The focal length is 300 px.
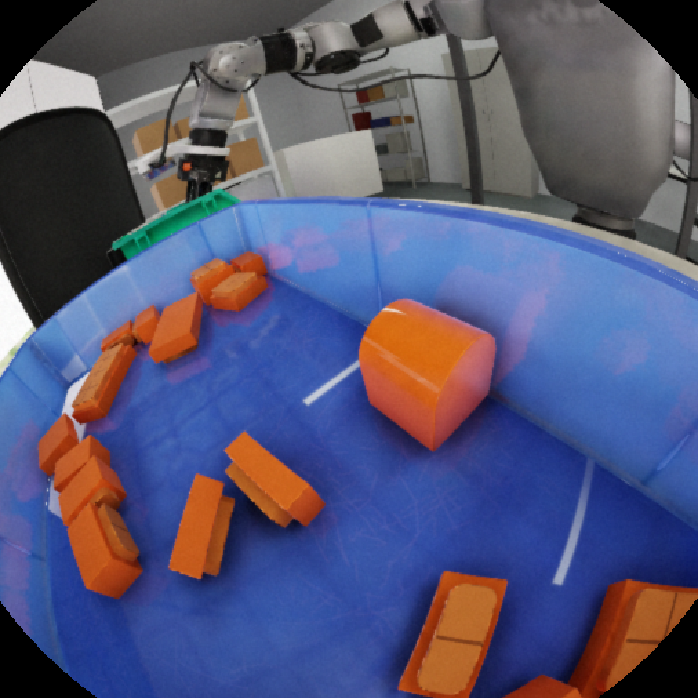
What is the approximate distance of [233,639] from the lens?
50mm

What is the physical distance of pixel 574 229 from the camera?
197 mm

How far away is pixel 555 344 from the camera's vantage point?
69mm

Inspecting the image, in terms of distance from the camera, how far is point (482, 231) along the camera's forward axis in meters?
0.072

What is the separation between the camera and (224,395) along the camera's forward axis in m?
0.130

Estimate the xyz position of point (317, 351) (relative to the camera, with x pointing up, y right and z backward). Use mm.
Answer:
(-1, -15, -139)

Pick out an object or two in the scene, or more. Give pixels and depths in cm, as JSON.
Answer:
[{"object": "long orange brick", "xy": [119, 356], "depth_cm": 16.6}, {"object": "small orange brick", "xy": [451, 633], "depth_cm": 3.7}, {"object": "orange half round block", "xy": [446, 356], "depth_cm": 7.2}]

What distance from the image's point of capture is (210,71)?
0.199m

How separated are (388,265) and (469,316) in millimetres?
39

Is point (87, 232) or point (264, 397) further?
point (87, 232)

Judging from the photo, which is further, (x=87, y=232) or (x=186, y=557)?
(x=87, y=232)

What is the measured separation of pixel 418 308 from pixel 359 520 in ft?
0.217

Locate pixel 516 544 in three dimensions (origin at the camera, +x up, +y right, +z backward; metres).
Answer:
(-0.052, 0.045, -0.058)

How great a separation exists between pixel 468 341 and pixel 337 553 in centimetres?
6.8

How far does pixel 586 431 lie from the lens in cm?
6.9

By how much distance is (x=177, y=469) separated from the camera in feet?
0.330

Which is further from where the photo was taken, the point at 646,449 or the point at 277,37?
the point at 277,37

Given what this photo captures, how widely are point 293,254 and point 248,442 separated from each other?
0.425 ft
